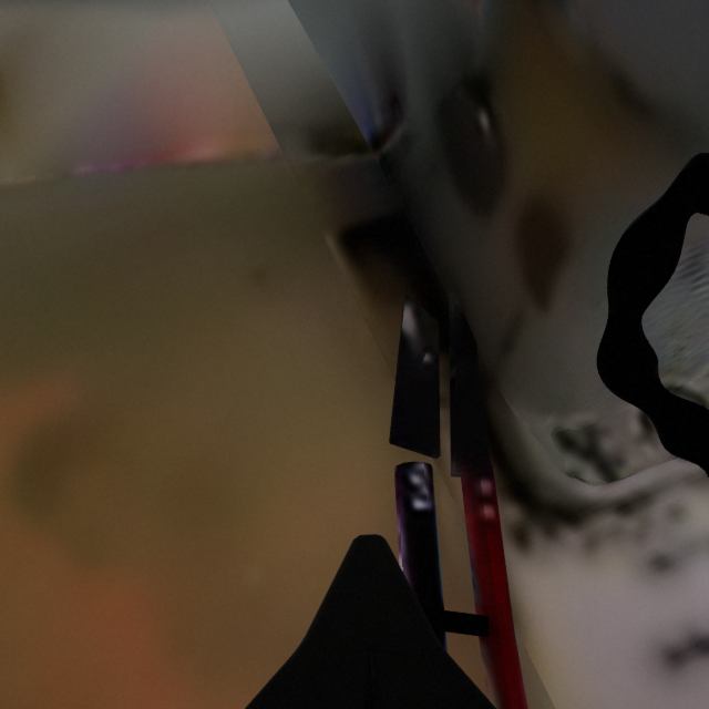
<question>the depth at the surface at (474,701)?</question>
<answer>The camera is separated from the surface at (474,701) by 0.07 m.</answer>
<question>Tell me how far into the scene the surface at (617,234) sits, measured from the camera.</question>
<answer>Measured from the camera, the surface at (617,234) is 0.11 m away.</answer>
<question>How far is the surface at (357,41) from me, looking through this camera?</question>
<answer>From where the picture was taken, the surface at (357,41) is about 0.19 m away.</answer>
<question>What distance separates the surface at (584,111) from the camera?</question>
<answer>In camera coordinates, the surface at (584,111) has a depth of 0.10 m.</answer>
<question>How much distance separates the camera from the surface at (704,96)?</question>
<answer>In camera coordinates, the surface at (704,96) has a depth of 0.08 m.</answer>
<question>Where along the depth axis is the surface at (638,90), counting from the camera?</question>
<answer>In camera coordinates, the surface at (638,90) has a depth of 0.09 m.</answer>
